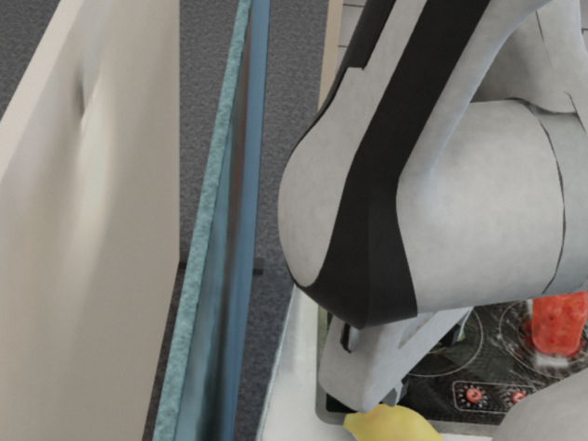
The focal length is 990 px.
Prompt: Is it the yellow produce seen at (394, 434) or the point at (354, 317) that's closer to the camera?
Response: The closer one is the point at (354, 317).

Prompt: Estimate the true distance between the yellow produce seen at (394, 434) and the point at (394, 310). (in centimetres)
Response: Somewhere around 28.6cm.

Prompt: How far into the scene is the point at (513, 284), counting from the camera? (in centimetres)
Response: The point at (513, 284) sits about 43.5cm away.

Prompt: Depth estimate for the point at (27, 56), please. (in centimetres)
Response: Depth: 226.7cm.

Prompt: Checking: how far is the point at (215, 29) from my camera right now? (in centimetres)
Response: Depth: 242.6cm.

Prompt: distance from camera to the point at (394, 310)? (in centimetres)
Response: About 42.6cm from the camera.

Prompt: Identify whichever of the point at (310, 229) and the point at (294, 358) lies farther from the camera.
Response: The point at (294, 358) is deeper.

